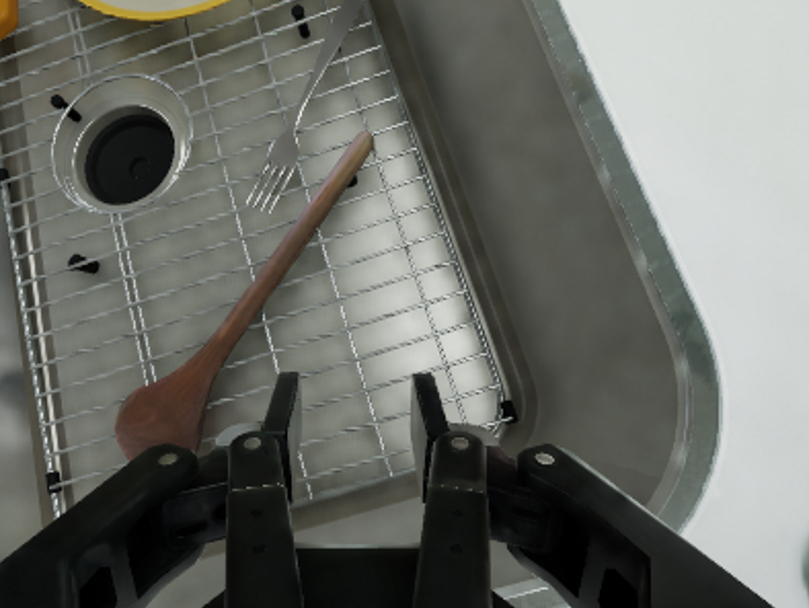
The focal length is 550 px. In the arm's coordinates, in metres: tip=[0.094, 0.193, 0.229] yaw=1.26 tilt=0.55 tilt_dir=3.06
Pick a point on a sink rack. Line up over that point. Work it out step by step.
Sink rack: at (56, 485)
Going straight down, the gripper lands at: (400, 408)
Offset right in the image ≈ -0.260 m
Offset up in the image ≈ -0.058 m
Image right, in the arm's axes = (cos(yaw), sin(yaw)) = (cos(1.26), sin(1.26)) = (0.306, 0.952)
Image up, in the arm's axes = (-sin(yaw), cos(yaw)) = (-0.952, 0.306)
Move = offset right × image right + offset up × image up = -0.260 × (0.306, 0.952) + (-0.058) × (-0.952, 0.306) = (-0.024, -0.265) m
New position = tip + move = (0.094, 0.193) + (-0.024, -0.265) = (0.070, -0.072) m
Distance to move = √((-0.024)² + (-0.265)²) = 0.266 m
Lined up already (within 0.02 m)? 0.266 ≥ 0.02, so no
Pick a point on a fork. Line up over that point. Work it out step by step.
Fork: at (339, 27)
Going straight down, the gripper lands at: (400, 408)
Offset right in the image ≈ -0.042 m
Offset up in the image ≈ 0.304 m
Image right, in the arm's axes = (cos(yaw), sin(yaw)) = (cos(1.26), sin(1.26)) = (0.306, 0.952)
Image up, in the arm's axes = (-sin(yaw), cos(yaw)) = (-0.952, 0.306)
Move = offset right × image right + offset up × image up = -0.042 × (0.306, 0.952) + 0.304 × (-0.952, 0.306) = (-0.302, 0.053) m
New position = tip + move = (0.094, 0.193) + (-0.302, 0.053) = (-0.208, 0.246) m
Distance to move = √((-0.302)² + 0.053²) = 0.307 m
Lined up already (within 0.02 m)? 0.307 ≥ 0.02, so no
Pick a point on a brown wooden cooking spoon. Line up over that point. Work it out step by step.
Brown wooden cooking spoon: at (179, 391)
Going straight down, the gripper lands at: (400, 408)
Offset right in the image ≈ -0.162 m
Offset up in the image ≈ 0.012 m
Image right, in the arm's axes = (cos(yaw), sin(yaw)) = (cos(1.26), sin(1.26)) = (0.306, 0.952)
Image up, in the arm's axes = (-sin(yaw), cos(yaw)) = (-0.952, 0.306)
Move = offset right × image right + offset up × image up = -0.162 × (0.306, 0.952) + 0.012 × (-0.952, 0.306) = (-0.061, -0.151) m
New position = tip + move = (0.094, 0.193) + (-0.061, -0.151) = (0.033, 0.042) m
Distance to move = √((-0.061)² + (-0.151)²) = 0.163 m
Lined up already (within 0.02 m)? 0.163 ≥ 0.02, so no
